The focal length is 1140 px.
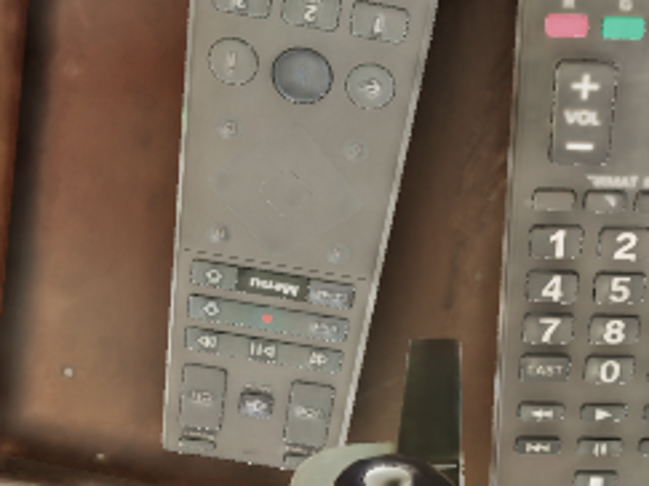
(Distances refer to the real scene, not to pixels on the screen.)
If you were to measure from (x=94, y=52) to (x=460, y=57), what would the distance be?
0.259 ft

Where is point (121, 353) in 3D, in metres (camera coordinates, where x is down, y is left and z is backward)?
(0.028, 0.050, -0.293)

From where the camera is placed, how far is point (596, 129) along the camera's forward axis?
22.2cm

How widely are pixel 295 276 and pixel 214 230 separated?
20mm

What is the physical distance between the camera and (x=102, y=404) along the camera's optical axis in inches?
11.85

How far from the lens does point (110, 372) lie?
0.30m

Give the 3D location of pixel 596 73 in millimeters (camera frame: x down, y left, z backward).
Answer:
(-33, -52, -217)

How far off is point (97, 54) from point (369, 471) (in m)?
0.16

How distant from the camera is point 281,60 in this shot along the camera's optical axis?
0.22 meters

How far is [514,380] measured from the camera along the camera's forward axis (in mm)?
254

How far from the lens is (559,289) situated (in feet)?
0.79

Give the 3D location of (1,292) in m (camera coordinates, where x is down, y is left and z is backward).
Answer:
(0.012, 0.077, -0.284)

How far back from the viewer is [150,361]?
0.961ft

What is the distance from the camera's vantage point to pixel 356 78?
22.5 centimetres

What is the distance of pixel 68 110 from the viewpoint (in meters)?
0.26

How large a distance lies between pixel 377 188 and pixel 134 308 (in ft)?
0.26
